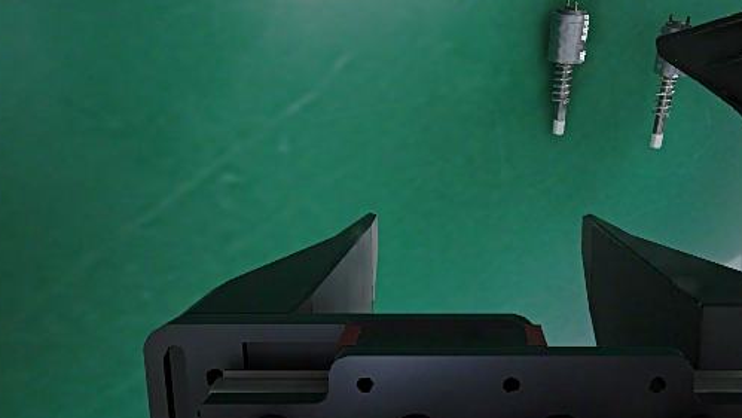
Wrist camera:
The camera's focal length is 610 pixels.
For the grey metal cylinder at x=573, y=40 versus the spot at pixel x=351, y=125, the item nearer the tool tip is the spot at pixel x=351, y=125.
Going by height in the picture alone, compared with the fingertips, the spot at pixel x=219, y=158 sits higher.
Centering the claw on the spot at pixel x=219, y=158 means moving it 0.134 m left and 0.011 m up.
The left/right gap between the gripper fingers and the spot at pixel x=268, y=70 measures 0.107 m left.
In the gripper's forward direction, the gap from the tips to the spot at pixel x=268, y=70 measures 0.157 m.
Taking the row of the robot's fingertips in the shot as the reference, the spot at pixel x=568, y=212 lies above it.
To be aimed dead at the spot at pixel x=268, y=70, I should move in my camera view up.
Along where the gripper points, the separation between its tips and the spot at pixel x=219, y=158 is 0.152 m.
